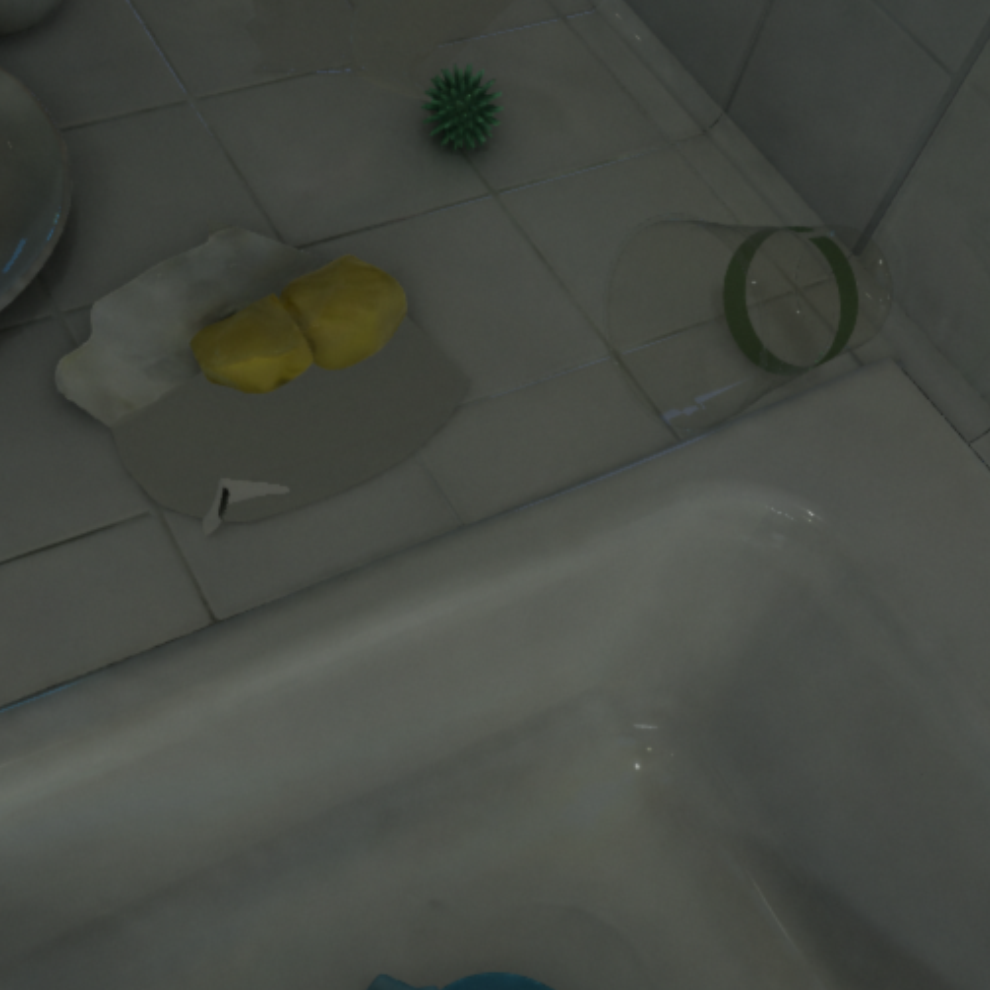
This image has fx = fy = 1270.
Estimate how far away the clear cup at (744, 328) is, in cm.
57.0
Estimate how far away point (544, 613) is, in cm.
55.9
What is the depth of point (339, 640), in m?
0.488
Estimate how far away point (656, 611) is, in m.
0.621
